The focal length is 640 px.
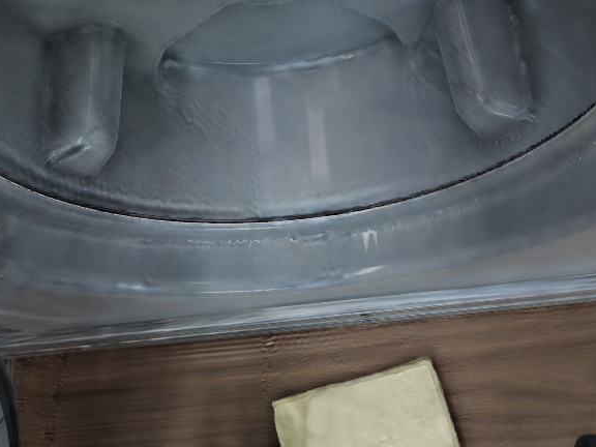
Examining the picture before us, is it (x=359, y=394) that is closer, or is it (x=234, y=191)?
(x=234, y=191)

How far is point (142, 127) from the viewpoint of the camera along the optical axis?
31.8 centimetres

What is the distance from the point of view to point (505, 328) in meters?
0.405

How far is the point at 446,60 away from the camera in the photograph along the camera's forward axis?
28.4 cm

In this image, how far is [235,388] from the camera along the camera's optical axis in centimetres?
41.0

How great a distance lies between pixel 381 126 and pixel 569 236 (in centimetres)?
10.6

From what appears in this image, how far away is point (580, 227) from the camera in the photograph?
27.3 cm

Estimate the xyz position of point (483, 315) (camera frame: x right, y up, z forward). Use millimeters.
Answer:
(117, -58, 409)

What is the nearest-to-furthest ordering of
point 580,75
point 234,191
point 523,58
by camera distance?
point 580,75
point 523,58
point 234,191

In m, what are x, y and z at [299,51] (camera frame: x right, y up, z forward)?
(0.001, 0.092, 0.344)

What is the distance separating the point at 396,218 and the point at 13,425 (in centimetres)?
21.0

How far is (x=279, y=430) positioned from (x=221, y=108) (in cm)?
19.7

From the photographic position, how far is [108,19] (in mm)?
275

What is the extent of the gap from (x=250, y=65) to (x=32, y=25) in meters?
0.118

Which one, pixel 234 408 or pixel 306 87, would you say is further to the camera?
pixel 234 408

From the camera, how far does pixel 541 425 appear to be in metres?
0.387

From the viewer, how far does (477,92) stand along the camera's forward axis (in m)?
0.272

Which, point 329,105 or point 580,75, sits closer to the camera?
point 580,75

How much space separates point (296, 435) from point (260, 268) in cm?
11.9

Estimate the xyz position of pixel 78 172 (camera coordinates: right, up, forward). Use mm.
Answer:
(-98, 23, 282)

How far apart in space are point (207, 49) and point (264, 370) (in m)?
0.203

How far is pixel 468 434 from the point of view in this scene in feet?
1.278

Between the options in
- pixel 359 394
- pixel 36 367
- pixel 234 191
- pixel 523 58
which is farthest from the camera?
pixel 36 367
